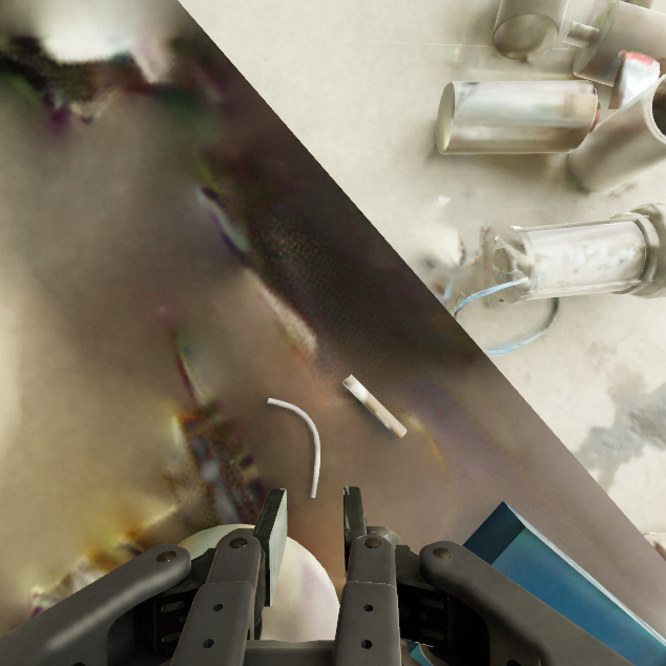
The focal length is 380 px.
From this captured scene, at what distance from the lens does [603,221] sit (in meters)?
0.698

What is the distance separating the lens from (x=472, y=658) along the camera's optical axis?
9.6 centimetres

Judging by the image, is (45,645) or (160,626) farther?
(160,626)

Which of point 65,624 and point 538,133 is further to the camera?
point 538,133

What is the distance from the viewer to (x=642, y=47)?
73.4 centimetres

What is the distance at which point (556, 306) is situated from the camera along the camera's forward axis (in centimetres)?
86.3

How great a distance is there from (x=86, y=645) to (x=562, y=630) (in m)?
0.099

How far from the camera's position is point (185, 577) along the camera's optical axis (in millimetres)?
102

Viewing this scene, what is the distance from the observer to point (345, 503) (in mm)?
136

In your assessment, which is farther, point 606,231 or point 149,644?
point 606,231

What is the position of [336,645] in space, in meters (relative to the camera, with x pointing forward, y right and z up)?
(0.071, 0.001, -0.058)

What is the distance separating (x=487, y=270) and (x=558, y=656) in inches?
34.55

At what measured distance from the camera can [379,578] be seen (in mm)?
94

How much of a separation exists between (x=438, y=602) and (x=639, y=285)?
83.2 cm

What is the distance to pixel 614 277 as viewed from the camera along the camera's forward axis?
0.702 meters

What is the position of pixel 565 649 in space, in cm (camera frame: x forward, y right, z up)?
(7.2, 4.4, -6.0)

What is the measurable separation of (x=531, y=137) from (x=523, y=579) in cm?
83.8
